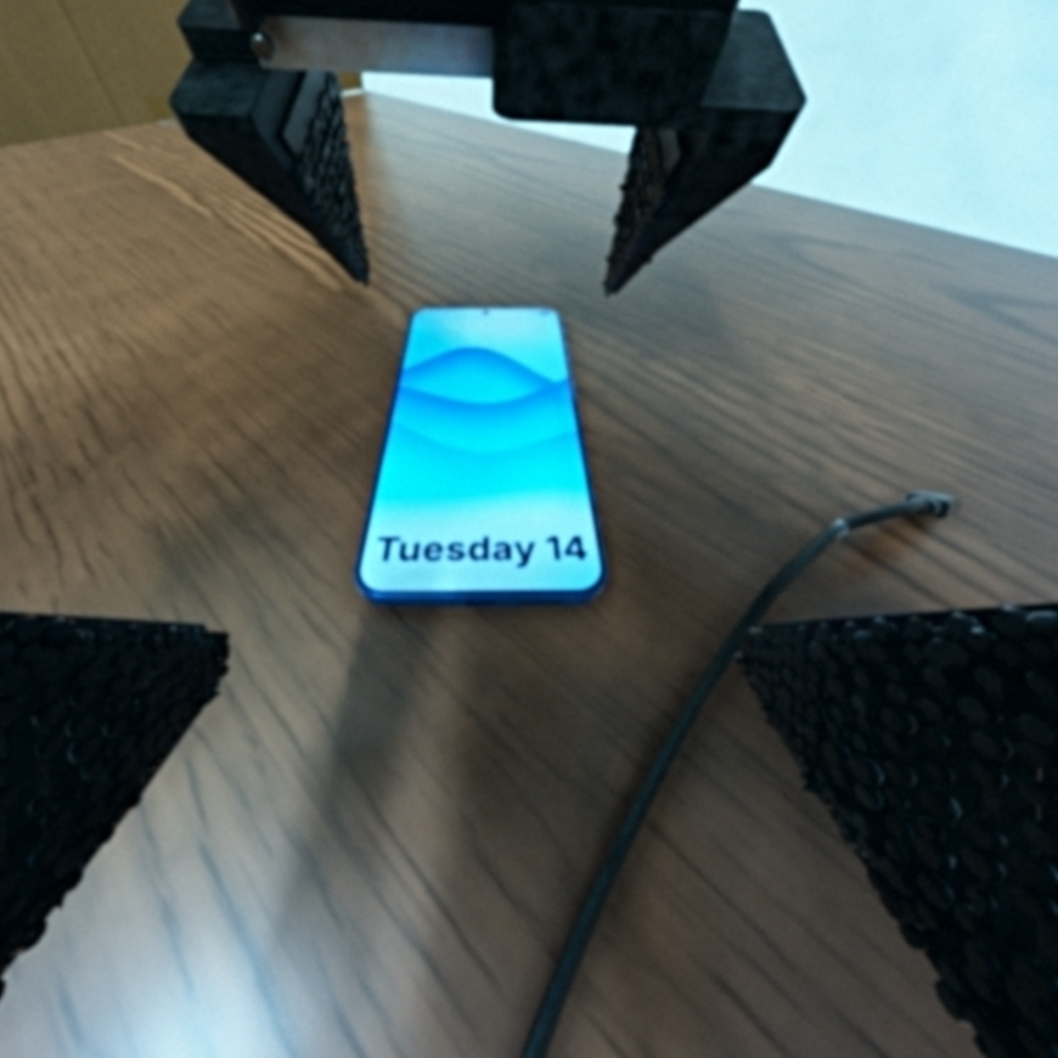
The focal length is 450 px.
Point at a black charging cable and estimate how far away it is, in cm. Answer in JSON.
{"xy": [684, 724], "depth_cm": 10.2}
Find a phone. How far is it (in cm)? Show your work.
Pixel: (480, 418)
Endpoints: (379, 458), (585, 456)
Apparent size = √((585 - 379)² + (458 - 456)²) = 206 px
Physical size ≈ 7.5 cm
Depth = focal length · physical size / apparent size = 450 · 7.5 / 206 = 16.4 cm
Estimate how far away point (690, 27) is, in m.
0.088
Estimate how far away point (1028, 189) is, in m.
0.295
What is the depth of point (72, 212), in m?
0.332
